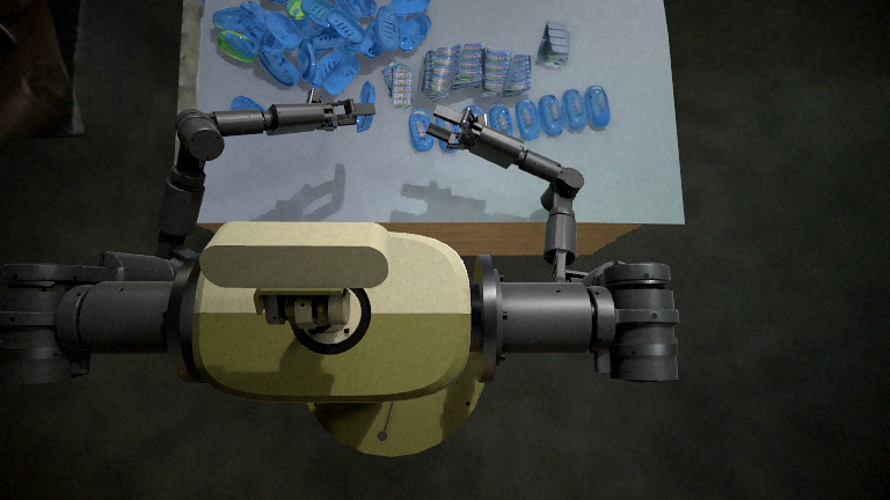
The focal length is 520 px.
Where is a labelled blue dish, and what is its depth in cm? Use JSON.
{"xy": [531, 119], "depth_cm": 129.1}
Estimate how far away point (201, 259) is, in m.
0.425
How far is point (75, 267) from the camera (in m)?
0.674
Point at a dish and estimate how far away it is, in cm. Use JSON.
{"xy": [417, 34], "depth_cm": 134.5}
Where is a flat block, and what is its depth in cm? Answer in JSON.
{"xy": [556, 56], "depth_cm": 133.8}
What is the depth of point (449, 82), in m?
1.283
